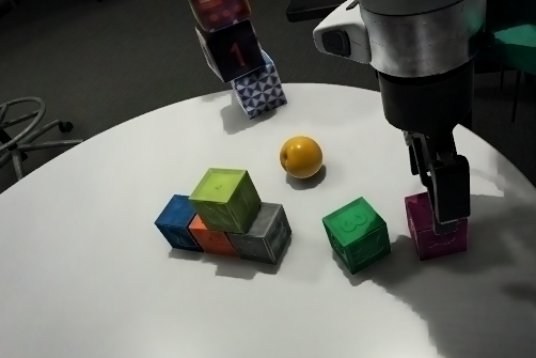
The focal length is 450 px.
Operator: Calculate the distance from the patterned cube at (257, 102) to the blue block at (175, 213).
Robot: 0.281 meters or so.
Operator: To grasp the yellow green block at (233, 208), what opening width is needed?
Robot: Maybe 0.086 meters.
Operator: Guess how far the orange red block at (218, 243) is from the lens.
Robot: It's roughly 0.572 meters from the lens.
